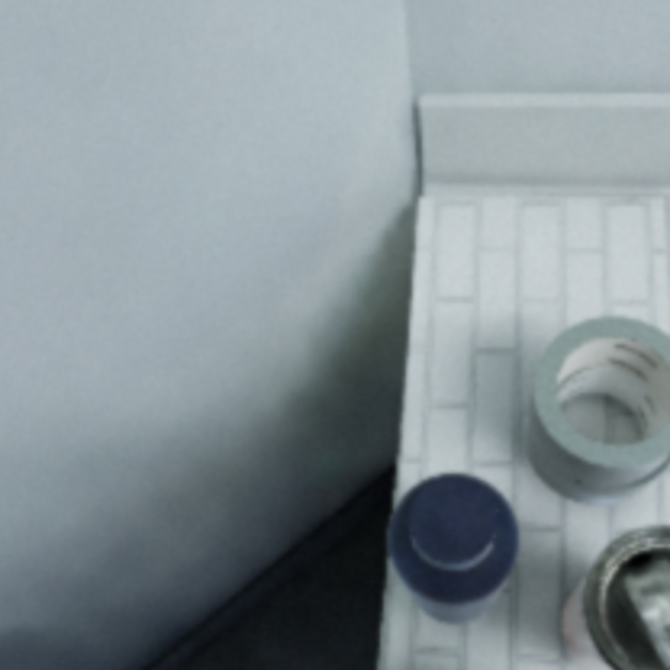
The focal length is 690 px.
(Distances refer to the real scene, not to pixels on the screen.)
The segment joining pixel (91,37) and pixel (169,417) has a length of 39.1 cm.
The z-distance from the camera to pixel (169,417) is 71.9 cm.
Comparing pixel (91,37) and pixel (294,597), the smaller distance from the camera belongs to pixel (91,37).
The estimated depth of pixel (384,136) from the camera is 61.4 cm.
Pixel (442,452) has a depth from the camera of 55.4 cm.
